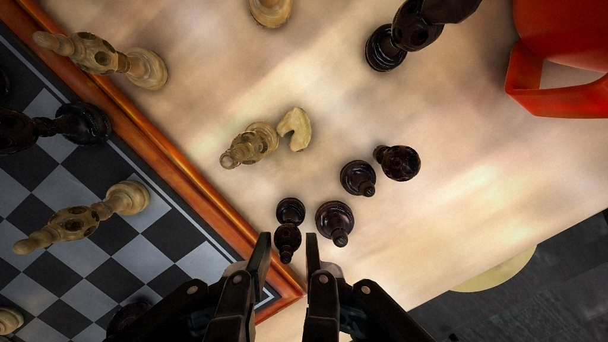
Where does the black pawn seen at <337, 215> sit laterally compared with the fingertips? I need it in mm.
right by 40 mm
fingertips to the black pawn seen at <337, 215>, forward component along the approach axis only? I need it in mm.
about 39 mm
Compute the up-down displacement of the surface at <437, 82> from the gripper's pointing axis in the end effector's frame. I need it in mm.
up by 111 mm
